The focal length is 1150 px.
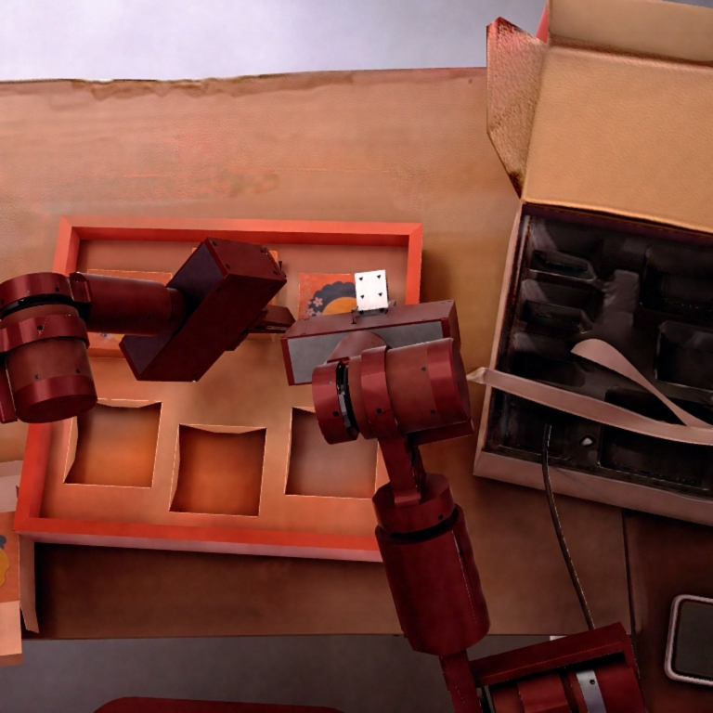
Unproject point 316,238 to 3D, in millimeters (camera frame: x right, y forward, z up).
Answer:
(-40, 1147, 118)

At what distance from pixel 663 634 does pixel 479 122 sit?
0.559 m

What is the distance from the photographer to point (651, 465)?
107.6cm

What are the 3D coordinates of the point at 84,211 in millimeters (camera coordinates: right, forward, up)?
(-289, 1220, 154)

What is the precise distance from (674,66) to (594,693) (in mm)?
714

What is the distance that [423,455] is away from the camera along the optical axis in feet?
3.678

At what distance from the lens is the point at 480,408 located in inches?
44.68

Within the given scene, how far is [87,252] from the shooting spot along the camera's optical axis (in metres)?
1.168

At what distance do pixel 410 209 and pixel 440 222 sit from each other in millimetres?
34

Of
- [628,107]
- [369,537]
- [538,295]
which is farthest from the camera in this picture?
[628,107]

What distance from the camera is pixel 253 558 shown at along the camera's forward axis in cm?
109.4

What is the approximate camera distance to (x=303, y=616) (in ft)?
3.525

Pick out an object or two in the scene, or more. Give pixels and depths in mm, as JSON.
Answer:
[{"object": "pale pink ribbon", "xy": [602, 354], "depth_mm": 1063}, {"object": "black cable", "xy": [546, 443], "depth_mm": 1024}]

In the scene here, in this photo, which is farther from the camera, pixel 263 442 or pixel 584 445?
pixel 263 442

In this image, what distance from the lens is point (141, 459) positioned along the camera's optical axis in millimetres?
1126

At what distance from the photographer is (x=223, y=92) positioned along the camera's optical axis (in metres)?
1.262

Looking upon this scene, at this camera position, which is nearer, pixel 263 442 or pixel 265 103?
pixel 263 442

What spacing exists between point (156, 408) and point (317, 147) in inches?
13.06
